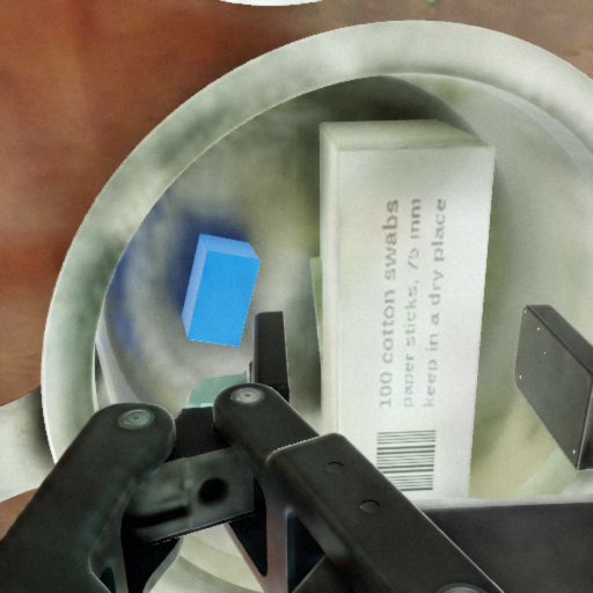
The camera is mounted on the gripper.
The blue toy brick at (x=209, y=290) sits 8.2 in from the camera.
From the viewpoint of this photo, the small white box at (x=408, y=390) is 7.3 in away.
The distance between the camera and the spot at (x=221, y=310) comes out to 8.3 in.
In camera coordinates, the spot at (x=590, y=195) has a depth of 7.1 in.
From the small white box at (x=408, y=390) to the spot at (x=399, y=1) it is 4.6 in.
The direct distance between the blue toy brick at (x=209, y=290) and the spot at (x=590, y=195) works out to 4.2 in.
The spot at (x=474, y=357) lies at roughly 7.2 in from the camera.
